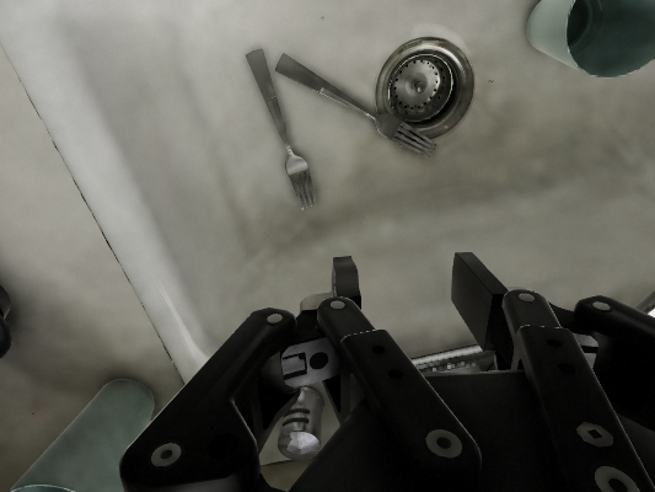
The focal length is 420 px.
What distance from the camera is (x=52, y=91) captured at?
11.62 inches

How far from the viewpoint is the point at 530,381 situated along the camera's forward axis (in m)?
0.089

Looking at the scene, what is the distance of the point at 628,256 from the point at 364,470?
427 millimetres

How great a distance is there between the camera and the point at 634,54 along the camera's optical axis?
0.364 m

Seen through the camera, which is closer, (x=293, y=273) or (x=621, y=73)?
(x=621, y=73)

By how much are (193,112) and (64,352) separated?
0.921ft

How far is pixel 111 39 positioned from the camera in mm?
342

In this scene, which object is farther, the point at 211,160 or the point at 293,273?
the point at 293,273

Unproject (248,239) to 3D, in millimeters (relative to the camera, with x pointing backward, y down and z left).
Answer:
(-529, -9, 100)

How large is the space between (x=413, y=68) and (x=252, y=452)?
50.9 cm

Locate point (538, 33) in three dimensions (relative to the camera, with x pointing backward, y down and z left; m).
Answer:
(-0.409, -0.207, -0.206)

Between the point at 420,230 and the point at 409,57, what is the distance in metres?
0.203

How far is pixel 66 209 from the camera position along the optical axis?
0.353m

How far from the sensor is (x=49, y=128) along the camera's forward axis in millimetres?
309

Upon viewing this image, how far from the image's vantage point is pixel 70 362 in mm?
425

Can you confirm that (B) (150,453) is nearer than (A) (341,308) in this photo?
Yes

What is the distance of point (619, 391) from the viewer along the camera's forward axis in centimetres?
11.7
